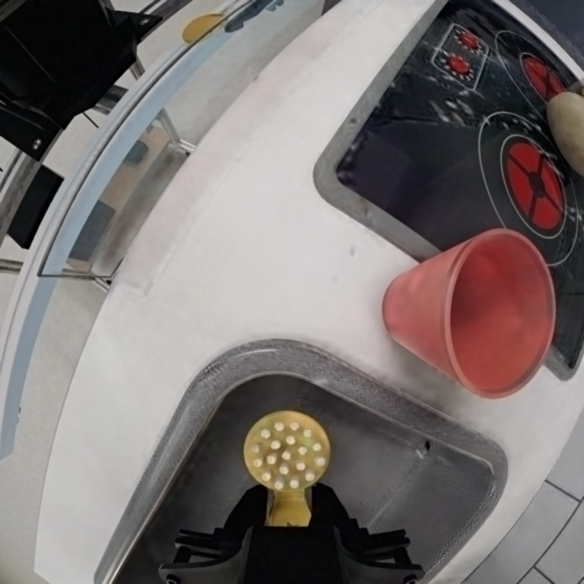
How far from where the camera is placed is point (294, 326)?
10.7 centimetres

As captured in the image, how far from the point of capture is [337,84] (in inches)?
4.35

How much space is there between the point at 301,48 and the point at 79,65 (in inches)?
5.13

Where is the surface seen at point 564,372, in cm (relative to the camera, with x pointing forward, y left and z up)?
(11.4, -15.7, -4.7)

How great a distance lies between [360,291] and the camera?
0.358ft

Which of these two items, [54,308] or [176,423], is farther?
[54,308]

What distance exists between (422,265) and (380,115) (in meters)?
0.07

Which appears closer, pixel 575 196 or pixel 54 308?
pixel 575 196

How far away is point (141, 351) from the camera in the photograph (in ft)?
0.34

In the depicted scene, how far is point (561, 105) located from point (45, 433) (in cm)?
135.6

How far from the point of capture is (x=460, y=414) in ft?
0.37

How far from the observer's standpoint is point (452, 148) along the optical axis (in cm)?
11.0

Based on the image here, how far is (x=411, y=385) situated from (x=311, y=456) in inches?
2.22

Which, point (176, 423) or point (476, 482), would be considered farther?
point (476, 482)

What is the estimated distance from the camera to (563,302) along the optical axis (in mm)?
114

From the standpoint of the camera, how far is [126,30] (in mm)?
121

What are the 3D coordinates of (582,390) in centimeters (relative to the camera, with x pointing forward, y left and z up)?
(12.1, -19.4, -6.6)
